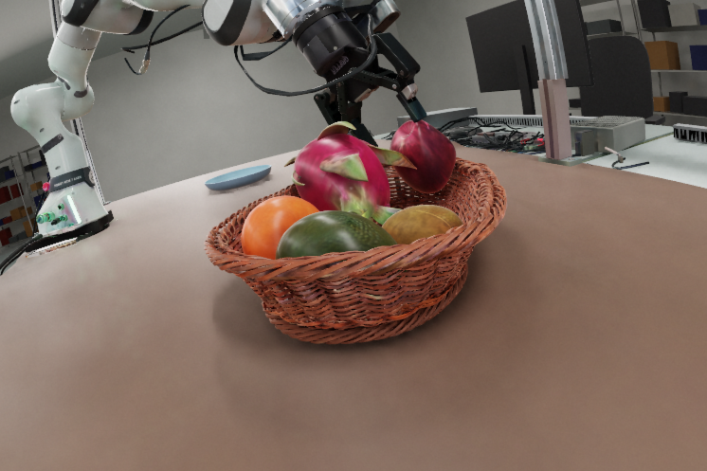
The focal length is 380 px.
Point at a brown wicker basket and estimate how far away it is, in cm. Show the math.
Location: (393, 307)
Endpoints: (246, 282), (498, 223)
Apparent size = sqrt((498 - 246)**2 + (282 - 223)**2) = 259 px
Real size ~ 16.2 cm
Distance from the camera = focal length * real size / apparent size = 380 * 16.2 / 259 = 23.8 cm
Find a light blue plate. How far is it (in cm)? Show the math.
Location: (240, 178)
Endpoints: (206, 187), (270, 169)
Apparent size = sqrt((270 - 206)**2 + (187 - 169)**2) = 66 px
Real size ~ 18.2 cm
Distance from the camera = focal length * real size / apparent size = 380 * 18.2 / 66 = 104.8 cm
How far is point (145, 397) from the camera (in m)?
0.23
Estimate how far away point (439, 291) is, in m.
0.24
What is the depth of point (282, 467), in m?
0.16
